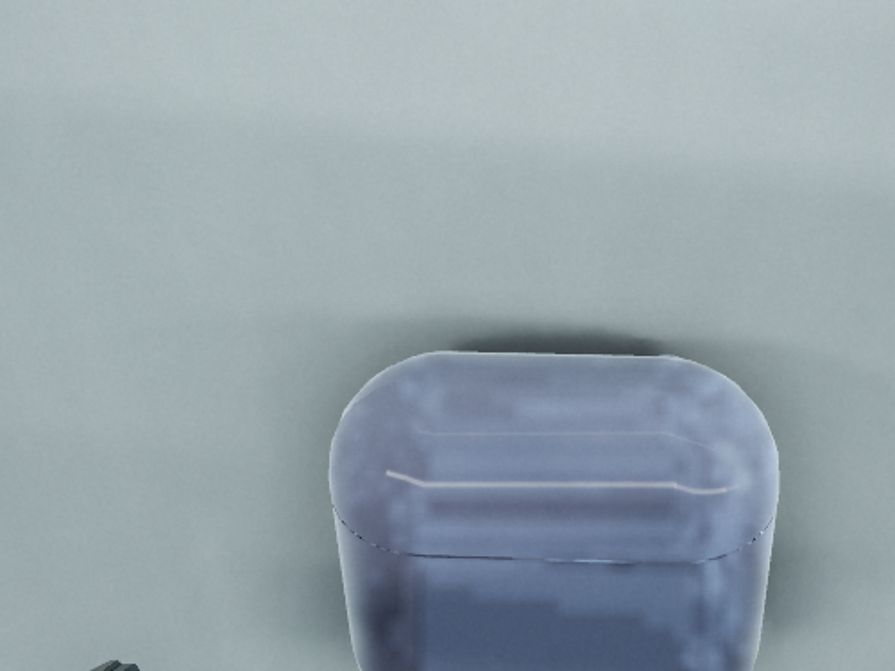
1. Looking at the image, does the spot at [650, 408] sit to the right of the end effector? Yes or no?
Yes.
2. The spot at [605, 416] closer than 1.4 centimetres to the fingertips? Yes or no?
No.
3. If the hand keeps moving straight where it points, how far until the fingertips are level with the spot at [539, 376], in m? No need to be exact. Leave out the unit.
0.01
